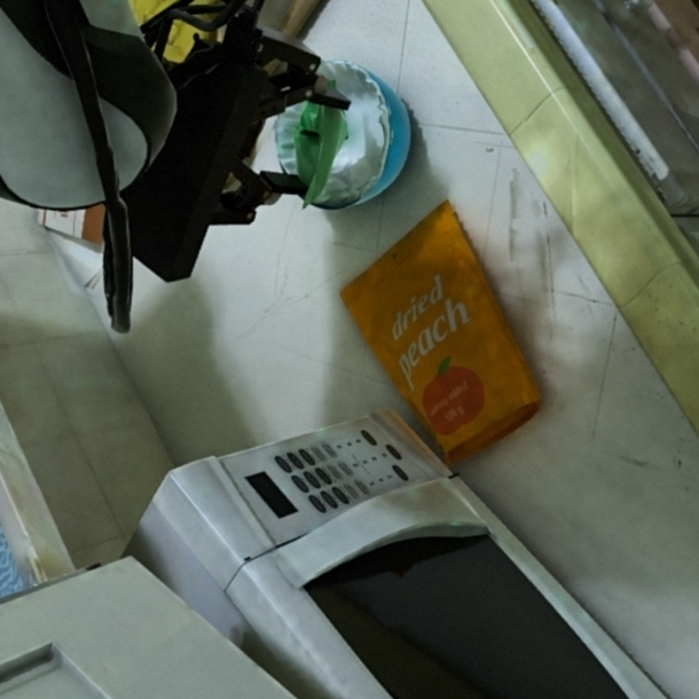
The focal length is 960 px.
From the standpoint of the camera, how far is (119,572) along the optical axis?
498 mm

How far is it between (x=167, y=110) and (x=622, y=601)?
494mm

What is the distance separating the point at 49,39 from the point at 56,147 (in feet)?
0.161

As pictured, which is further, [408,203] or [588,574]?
[408,203]

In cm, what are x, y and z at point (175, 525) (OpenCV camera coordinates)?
(-10.9, 11.0, 60.5)

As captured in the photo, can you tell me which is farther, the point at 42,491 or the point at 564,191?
the point at 42,491

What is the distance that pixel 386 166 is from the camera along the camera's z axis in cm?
74.1

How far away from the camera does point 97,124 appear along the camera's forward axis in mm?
385

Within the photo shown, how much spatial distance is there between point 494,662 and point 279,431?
0.359 metres

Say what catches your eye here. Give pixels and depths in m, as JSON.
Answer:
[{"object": "orange bag", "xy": [414, 323], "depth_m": 0.765}]

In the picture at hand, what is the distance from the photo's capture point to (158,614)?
18.73 inches

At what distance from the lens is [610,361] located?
2.269 ft

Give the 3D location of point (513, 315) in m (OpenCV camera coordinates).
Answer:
(0.128, -0.026, 0.737)

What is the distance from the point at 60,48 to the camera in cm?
37.3

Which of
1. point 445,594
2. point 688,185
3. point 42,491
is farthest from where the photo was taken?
point 42,491

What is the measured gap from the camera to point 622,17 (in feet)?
3.001

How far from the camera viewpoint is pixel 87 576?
1.600 ft

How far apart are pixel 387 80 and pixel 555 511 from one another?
0.372m
